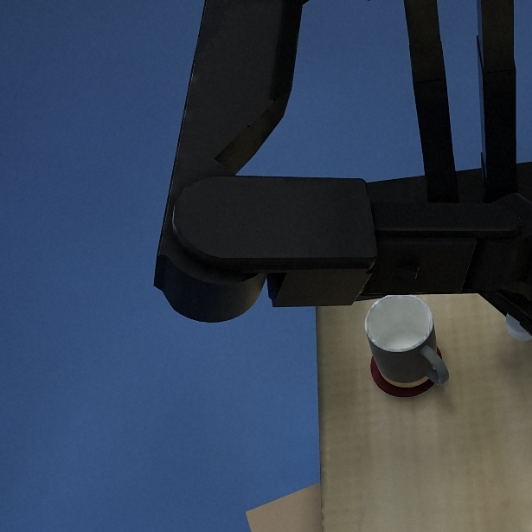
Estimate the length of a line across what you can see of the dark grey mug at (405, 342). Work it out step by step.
True size ≈ 7.7 cm
Opposite edges: (372, 352), (434, 334)
Apparent size = √((434 − 372)² + (352 − 334)²) = 65 px
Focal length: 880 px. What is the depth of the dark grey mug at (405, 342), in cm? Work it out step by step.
Distance from the camera = focal length × true size / apparent size = 880 × 7.7 / 65 = 104.2 cm
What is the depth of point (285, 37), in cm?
83.2
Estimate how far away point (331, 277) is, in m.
0.753
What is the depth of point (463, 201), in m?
1.833
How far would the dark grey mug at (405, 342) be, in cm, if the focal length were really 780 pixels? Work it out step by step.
Distance from the camera = focal length × true size / apparent size = 780 × 7.7 / 65 = 92.4 cm
